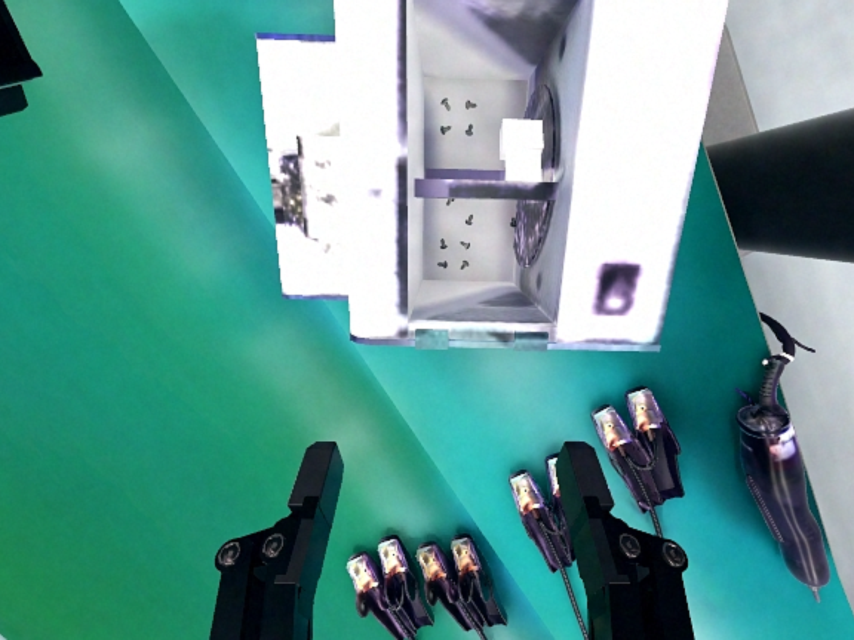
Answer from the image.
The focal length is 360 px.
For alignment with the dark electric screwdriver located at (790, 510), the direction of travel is right.
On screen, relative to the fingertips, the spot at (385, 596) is lower.
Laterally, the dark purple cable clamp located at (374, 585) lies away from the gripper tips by 7 cm left.
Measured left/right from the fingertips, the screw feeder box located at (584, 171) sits 4 cm right.
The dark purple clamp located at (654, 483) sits 29 cm from the gripper's fingertips.
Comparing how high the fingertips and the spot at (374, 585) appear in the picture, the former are higher.
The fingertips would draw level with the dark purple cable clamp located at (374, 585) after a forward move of 4 cm.
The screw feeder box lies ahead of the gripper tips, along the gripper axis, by 6 cm.
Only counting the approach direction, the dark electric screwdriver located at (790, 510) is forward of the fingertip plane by 7 cm.
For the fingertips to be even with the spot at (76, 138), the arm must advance 22 cm.
